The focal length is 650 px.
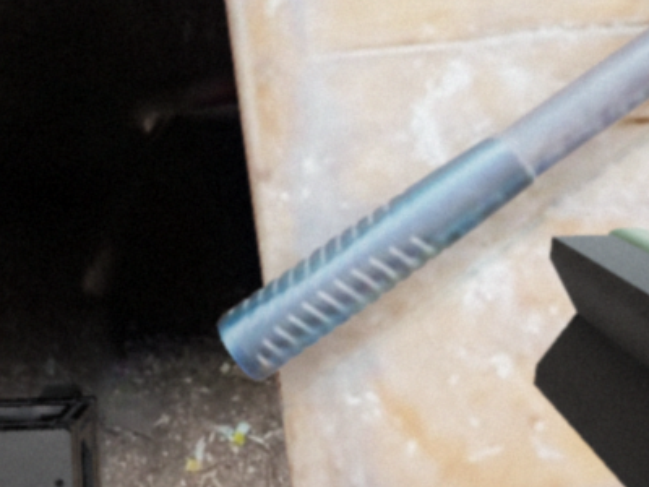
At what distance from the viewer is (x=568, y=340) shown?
3.59 inches

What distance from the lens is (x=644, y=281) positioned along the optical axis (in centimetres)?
7.3

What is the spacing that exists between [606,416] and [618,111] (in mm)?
208

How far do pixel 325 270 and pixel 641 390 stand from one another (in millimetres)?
174

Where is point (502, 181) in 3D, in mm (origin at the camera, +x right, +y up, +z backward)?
(63, 23, -254)

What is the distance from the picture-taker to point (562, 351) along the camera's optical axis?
0.091 m

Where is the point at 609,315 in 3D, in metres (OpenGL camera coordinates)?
(0.032, -0.008, -0.080)

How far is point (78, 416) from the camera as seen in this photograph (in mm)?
718

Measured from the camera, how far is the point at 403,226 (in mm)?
249

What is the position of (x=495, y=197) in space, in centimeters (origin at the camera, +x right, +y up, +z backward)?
(6.1, 1.7, -25.5)

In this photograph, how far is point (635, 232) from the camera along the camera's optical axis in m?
0.087

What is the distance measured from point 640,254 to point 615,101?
19.7 cm

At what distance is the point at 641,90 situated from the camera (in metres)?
0.261

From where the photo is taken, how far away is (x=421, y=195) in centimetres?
25.2

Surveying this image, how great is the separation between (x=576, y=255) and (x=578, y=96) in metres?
0.194

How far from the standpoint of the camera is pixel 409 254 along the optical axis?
25.1 centimetres
